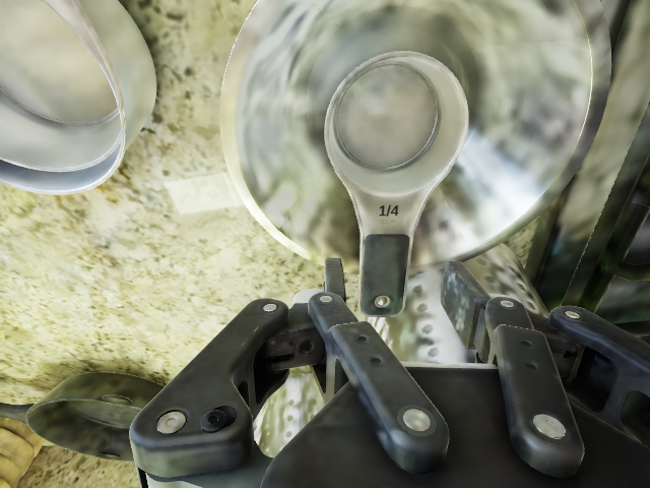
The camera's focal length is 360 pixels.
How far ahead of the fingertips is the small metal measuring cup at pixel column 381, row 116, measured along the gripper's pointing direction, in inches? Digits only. 1.2
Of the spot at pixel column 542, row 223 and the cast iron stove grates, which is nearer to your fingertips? spot at pixel column 542, row 223
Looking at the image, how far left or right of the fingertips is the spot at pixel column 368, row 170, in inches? left: 0.3
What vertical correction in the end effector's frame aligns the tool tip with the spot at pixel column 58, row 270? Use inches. down: 1.4
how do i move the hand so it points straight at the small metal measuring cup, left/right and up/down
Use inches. left: 0.1, then up: 2.7
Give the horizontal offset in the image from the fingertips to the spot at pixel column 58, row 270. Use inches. left: 8.7
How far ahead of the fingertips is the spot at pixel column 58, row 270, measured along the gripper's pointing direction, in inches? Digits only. 3.3
